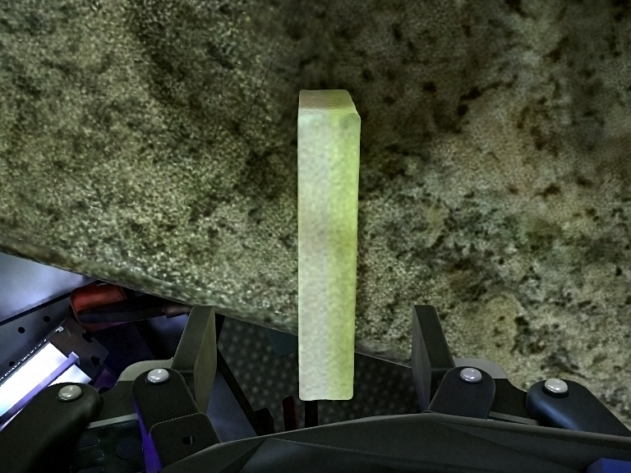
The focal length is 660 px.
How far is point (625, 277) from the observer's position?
31.8 cm

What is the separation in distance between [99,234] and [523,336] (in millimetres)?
212

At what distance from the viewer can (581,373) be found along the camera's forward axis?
1.102ft

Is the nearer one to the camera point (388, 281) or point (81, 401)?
point (81, 401)

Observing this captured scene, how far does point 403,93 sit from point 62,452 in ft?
0.668

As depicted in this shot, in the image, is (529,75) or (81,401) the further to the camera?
(529,75)

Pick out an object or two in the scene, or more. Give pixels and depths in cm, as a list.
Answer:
- yellow rectangular block [320, 178]: 23.0 cm

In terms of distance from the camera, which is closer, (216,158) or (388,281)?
(216,158)

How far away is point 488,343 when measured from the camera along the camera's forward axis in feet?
1.082

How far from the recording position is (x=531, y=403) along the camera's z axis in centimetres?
14.5

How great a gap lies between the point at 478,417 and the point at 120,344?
0.483 m

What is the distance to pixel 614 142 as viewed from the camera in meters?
0.295

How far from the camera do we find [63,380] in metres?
0.530

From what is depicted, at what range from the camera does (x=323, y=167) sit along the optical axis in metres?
0.228

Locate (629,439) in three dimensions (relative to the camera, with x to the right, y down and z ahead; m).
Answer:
(0.015, 0.010, 0.031)

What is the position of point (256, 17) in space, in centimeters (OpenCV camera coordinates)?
(-2.5, -9.2, 27.6)

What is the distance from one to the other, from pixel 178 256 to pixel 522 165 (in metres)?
0.165

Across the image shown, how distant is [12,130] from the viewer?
11.47 inches
